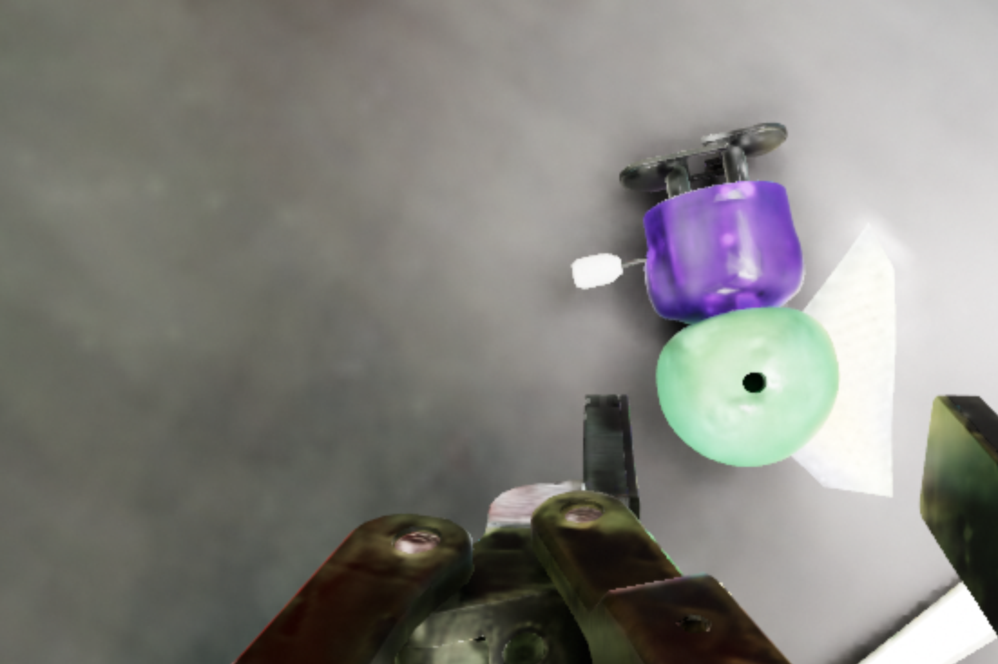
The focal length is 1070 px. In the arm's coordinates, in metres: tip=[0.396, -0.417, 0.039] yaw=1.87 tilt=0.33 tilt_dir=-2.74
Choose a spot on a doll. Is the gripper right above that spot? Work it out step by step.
Doll: pixel (734, 277)
Where the gripper would land: (759, 432)
Error right in the image ≈ -0.004 m
Error up in the image ≈ 0.027 m
Image right, in the arm's axes = (cos(yaw), sin(yaw)) = (cos(1.87), sin(1.87)) = (-0.295, 0.956)
Image up, in the arm's axes = (-sin(yaw), cos(yaw)) = (-0.956, -0.295)
Move = error right × image right + error up × image up = -0.004 × (-0.295, 0.956) + 0.027 × (-0.956, -0.295) = (-0.025, -0.012) m
New position = tip + move = (0.396, -0.417) + (-0.025, -0.012) = (0.371, -0.429) m
Length of the move = √((-0.025)² + (-0.012)²) = 0.028 m
Lined up (within 0.02 m)? 0.028 ≥ 0.02, so no
